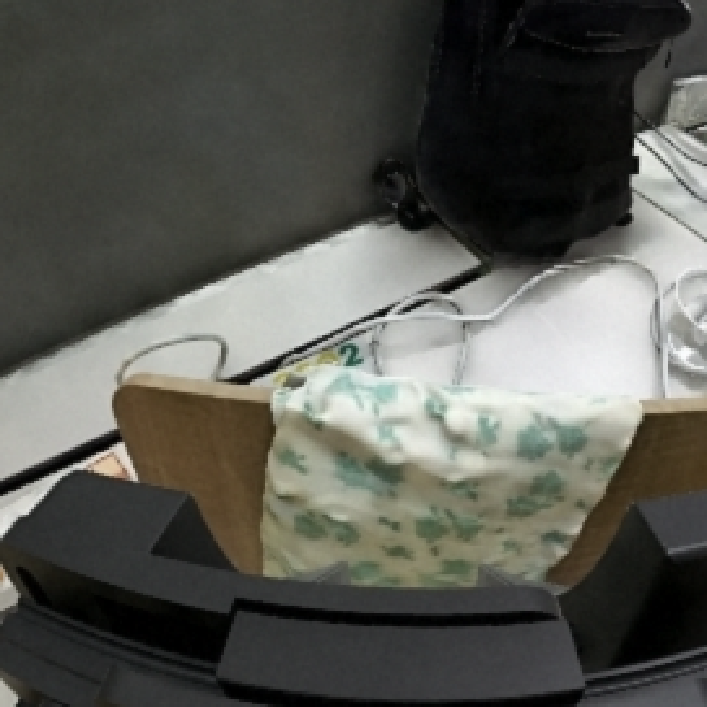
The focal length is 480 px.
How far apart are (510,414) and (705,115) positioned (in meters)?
1.250

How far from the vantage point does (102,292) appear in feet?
1.777

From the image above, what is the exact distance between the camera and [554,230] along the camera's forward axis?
531mm

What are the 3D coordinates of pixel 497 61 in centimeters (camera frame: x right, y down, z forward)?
(14.4, -30.7, 42.4)

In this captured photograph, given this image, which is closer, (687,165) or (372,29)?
(372,29)

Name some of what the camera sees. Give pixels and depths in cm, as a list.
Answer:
- black backpack [567, 55]: 40.4 cm

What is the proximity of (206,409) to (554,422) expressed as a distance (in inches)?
5.23

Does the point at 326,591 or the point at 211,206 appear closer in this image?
the point at 326,591

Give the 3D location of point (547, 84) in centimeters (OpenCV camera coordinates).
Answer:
(20.4, -29.0, 43.2)

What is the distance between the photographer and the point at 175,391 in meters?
0.187

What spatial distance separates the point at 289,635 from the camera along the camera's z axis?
0.037 meters

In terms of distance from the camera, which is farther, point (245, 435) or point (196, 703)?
point (245, 435)

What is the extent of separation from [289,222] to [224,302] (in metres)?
0.136

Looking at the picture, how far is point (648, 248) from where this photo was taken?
1.892 ft

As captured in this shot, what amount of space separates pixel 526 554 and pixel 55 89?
20.07 inches

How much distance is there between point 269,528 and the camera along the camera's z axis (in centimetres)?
20.0

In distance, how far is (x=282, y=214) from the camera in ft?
1.943

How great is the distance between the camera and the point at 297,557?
19.2cm
